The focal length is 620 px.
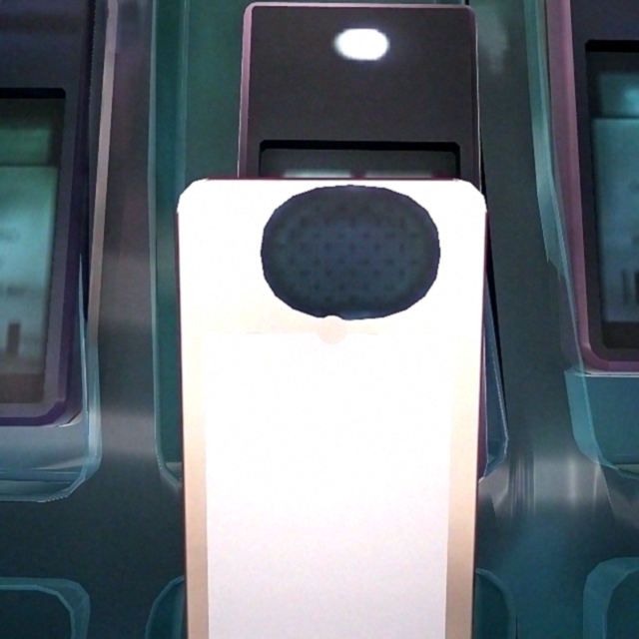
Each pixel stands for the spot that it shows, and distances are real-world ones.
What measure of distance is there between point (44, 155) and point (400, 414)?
0.097 metres

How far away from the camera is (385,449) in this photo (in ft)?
0.359

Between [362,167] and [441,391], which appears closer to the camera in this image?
[441,391]

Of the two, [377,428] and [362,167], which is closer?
[377,428]

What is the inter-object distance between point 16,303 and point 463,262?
9.4cm

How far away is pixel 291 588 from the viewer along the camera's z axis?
0.369 ft

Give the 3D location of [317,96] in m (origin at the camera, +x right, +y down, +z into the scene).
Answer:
(-0.001, -0.049, 0.136)

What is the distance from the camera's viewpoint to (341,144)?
0.136 meters

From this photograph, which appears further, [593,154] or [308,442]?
[593,154]

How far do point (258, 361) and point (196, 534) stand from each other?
0.033m

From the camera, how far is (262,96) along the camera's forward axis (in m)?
0.136

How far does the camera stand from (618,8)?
0.139 metres

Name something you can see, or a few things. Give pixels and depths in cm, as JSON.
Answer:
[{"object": "flip phone", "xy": [302, 319], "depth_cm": 10.7}]

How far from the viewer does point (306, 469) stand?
0.360 feet

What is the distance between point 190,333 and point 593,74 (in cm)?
10.8

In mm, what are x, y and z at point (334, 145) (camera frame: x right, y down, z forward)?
(3, -38, 137)

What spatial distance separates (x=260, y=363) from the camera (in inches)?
4.24

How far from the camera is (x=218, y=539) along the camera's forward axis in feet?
0.365
